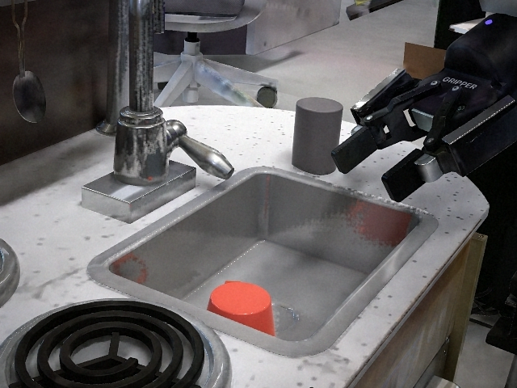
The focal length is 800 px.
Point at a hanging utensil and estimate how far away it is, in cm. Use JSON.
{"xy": [28, 87], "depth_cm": 63.9}
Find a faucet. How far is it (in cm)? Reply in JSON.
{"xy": [144, 22], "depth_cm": 60.3}
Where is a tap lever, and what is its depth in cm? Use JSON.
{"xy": [204, 157], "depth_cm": 67.4}
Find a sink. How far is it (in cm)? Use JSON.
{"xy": [326, 236], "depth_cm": 71.9}
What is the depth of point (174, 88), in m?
2.306
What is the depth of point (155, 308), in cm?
48.7
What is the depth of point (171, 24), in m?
2.232
